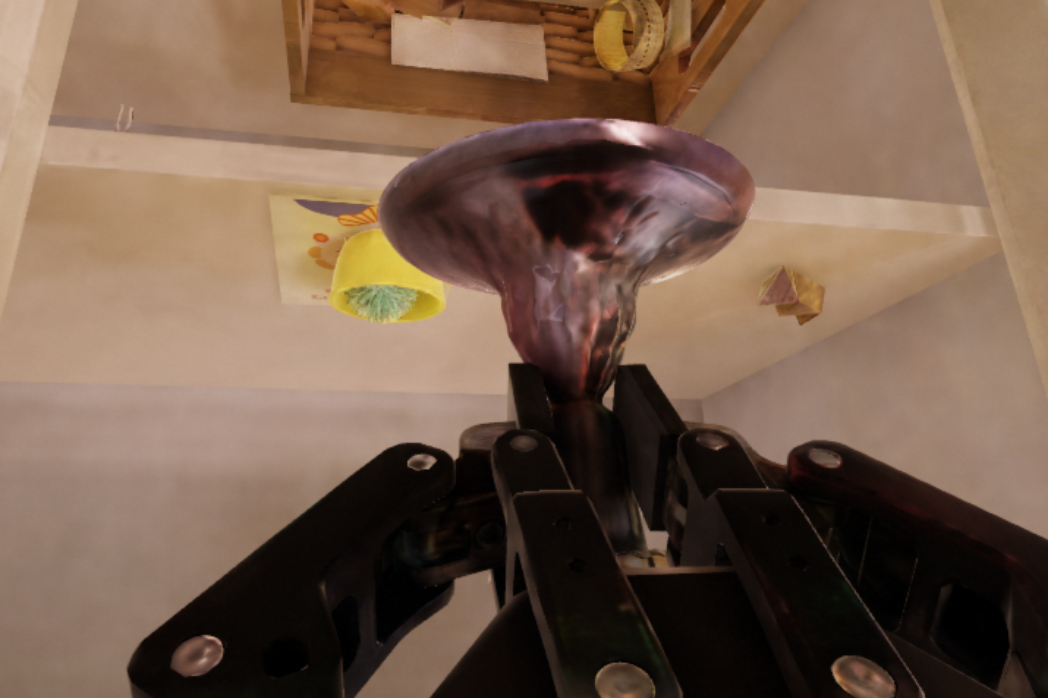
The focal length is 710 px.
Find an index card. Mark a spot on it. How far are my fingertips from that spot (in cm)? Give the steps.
Where the fingertips would meet: pixel (574, 401), depth ≈ 17.4 cm
Index card: pixel (477, 53), depth ≈ 55.3 cm
Ahead = object depth − fingertip depth = 55.3 − 17.4 = 37.9 cm
Right of the fingertips ≈ -3.4 cm
Down from the fingertips ≈ -21.4 cm
Straight-line distance = √(ahead² + right² + down²) = √(37.9² + (-3.4)² + (-21.4)²) = 43.7 cm
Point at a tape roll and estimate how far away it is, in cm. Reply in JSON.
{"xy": [609, 52], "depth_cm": 56.8}
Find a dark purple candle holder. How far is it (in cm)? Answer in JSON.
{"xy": [588, 223], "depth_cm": 15.7}
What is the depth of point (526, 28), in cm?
55.7
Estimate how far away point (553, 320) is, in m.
0.163
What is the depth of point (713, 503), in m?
0.107
